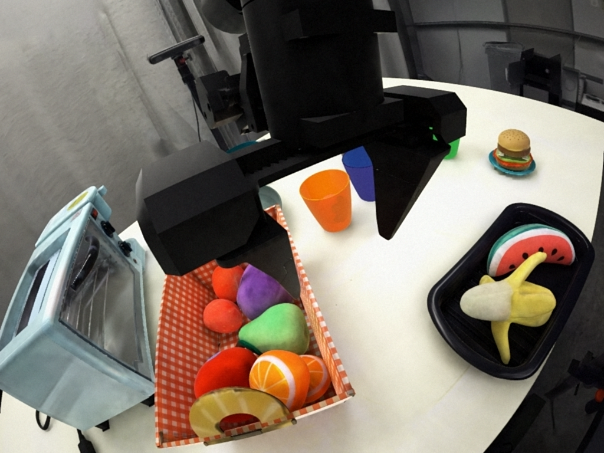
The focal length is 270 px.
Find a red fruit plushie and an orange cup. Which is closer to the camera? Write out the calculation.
Red fruit plushie: pixel (215, 318), depth ~ 31.9 cm
Orange cup: pixel (325, 182), depth ~ 44.2 cm
Depths: 31.9 < 44.2
Closer to the camera: red fruit plushie
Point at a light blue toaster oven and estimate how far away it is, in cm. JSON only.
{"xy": [46, 347], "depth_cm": 17.3}
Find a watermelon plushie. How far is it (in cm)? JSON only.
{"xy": [558, 251], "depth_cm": 22.9}
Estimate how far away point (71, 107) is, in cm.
77.7
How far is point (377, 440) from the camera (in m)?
0.201
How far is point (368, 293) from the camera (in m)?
0.335
